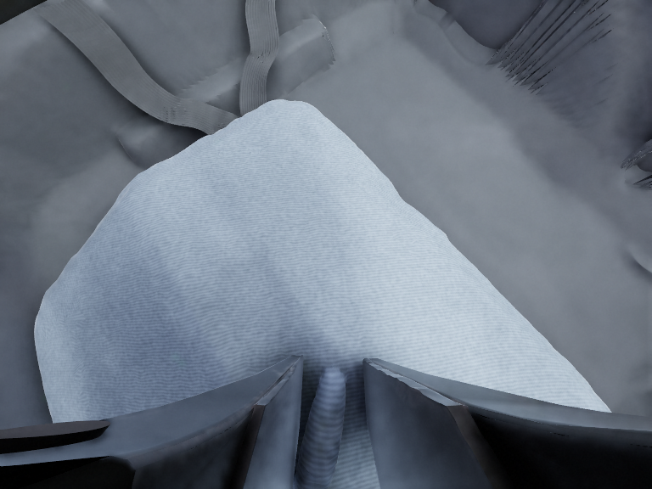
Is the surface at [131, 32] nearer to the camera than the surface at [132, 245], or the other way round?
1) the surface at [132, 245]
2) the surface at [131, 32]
1
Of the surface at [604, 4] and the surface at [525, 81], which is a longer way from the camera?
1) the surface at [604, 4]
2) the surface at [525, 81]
2
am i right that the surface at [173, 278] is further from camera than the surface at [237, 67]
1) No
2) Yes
1
